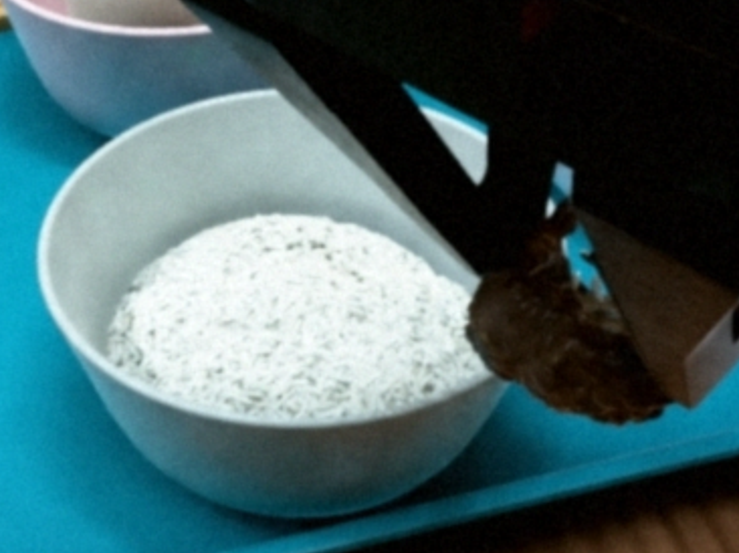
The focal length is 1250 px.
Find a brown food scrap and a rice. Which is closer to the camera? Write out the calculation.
Brown food scrap: at (528, 281), depth ~ 19.3 cm
Rice: at (275, 305), depth ~ 29.4 cm
Comparison: 19.3 < 29.4
Closer: brown food scrap
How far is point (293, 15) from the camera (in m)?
0.141
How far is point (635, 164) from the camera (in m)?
0.114
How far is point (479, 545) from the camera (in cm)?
28.6
